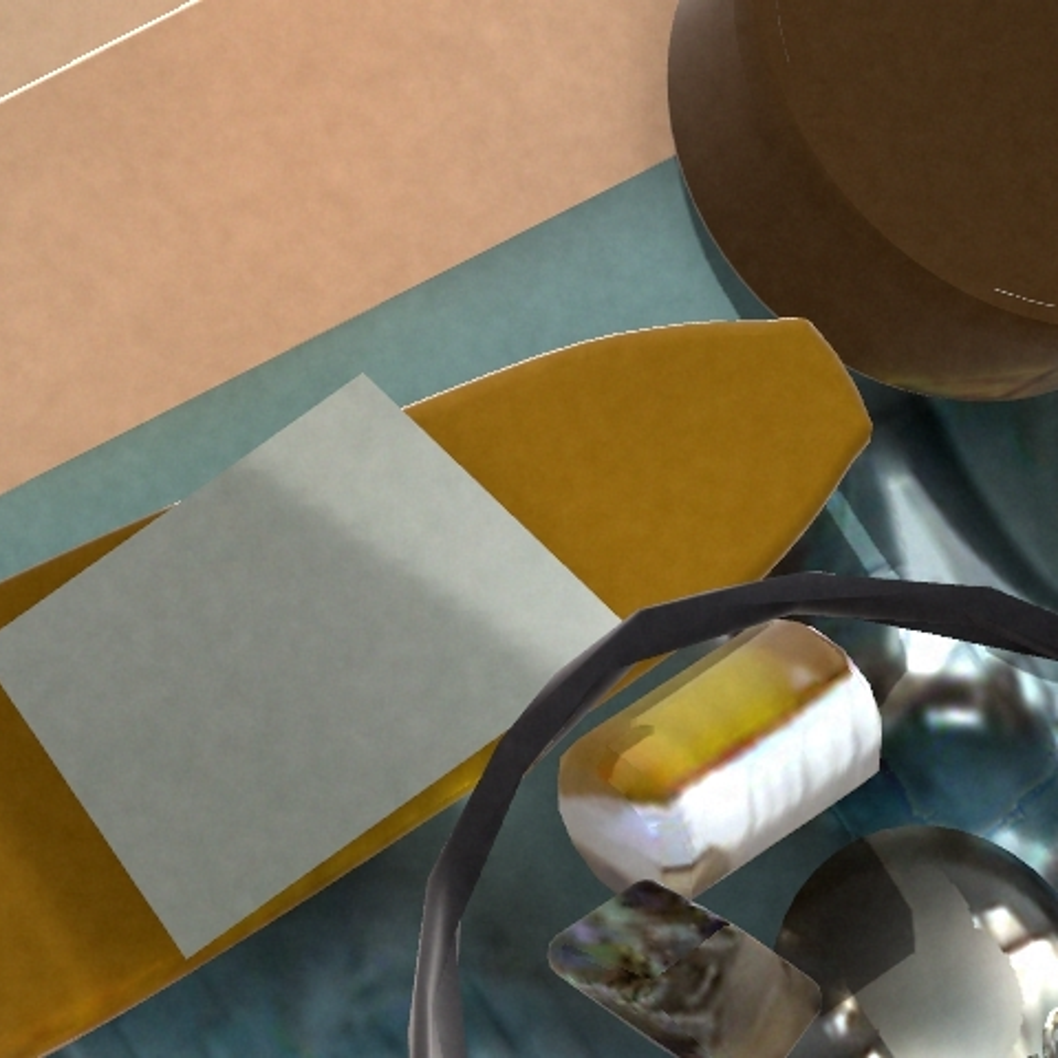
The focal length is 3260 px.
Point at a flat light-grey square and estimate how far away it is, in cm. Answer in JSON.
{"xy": [254, 719], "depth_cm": 50.3}
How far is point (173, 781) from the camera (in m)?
0.495
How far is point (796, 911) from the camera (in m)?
0.566
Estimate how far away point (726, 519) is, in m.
0.553
